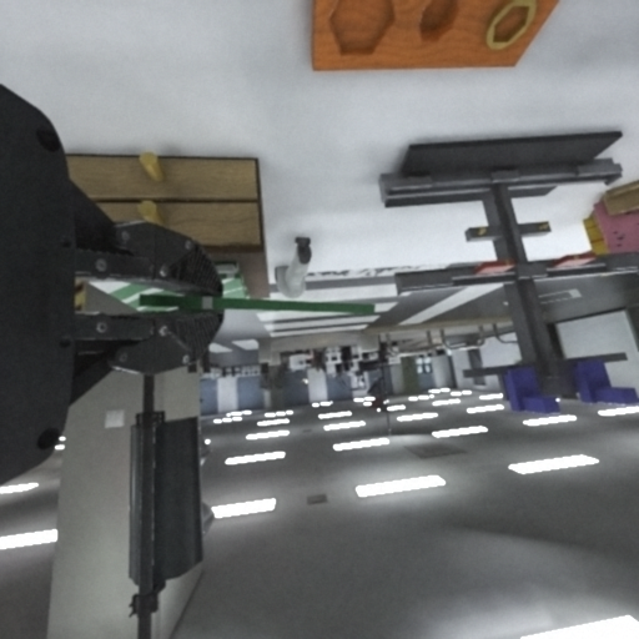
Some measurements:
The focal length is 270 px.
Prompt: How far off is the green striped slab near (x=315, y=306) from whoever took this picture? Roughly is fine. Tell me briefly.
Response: 7 inches or so.

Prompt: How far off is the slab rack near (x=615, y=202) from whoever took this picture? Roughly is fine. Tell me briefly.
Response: 18 inches or so.

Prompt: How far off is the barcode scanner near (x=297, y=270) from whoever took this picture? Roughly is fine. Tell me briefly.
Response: 21 inches or so.

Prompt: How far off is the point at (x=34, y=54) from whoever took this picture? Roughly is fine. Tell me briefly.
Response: 8 inches or so.

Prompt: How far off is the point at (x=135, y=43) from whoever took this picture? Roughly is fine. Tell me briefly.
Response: 8 inches or so.

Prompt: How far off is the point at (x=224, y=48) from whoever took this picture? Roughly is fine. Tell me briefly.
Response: 8 inches or so.

